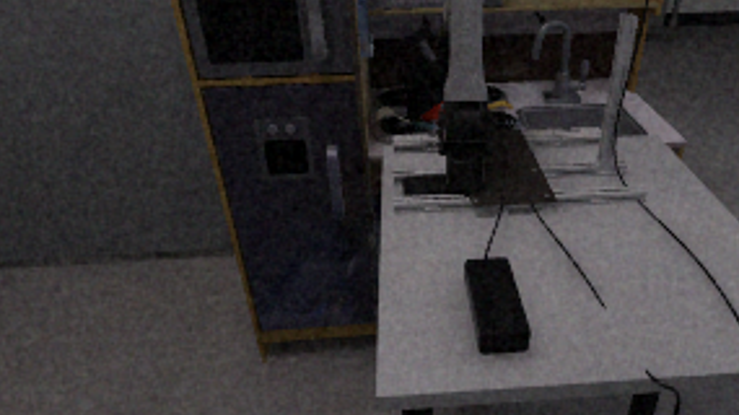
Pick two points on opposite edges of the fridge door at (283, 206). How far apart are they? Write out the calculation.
Real size ≈ 28.5 cm
Opposite edges: (233, 211), (365, 199)
Size in the image = sqrt((365 - 233)^2 + (211 - 199)^2) = 133 px
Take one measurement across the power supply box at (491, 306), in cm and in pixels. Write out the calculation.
Real size ≈ 6.1 cm
Opposite edges: (469, 311), (520, 301)
Size in the image = sqrt((520 - 469)^2 + (311 - 301)^2) = 52 px
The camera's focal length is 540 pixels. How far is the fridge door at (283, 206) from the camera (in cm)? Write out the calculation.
Distance from the camera = focal length * real size / size in the image = 540 * 28.5 / 133 = 115.7 cm
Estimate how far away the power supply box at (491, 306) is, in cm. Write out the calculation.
Distance from the camera = focal length * real size / size in the image = 540 * 6.1 / 52 = 63.3 cm
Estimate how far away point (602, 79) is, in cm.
149.0
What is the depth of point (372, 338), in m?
1.481
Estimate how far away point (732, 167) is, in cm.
227.1
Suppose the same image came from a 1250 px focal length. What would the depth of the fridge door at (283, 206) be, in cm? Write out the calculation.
Distance from the camera = focal length * real size / size in the image = 1250 * 28.5 / 133 = 267.9 cm
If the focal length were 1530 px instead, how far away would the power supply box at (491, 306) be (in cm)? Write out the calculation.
Distance from the camera = focal length * real size / size in the image = 1530 * 6.1 / 52 = 179.5 cm
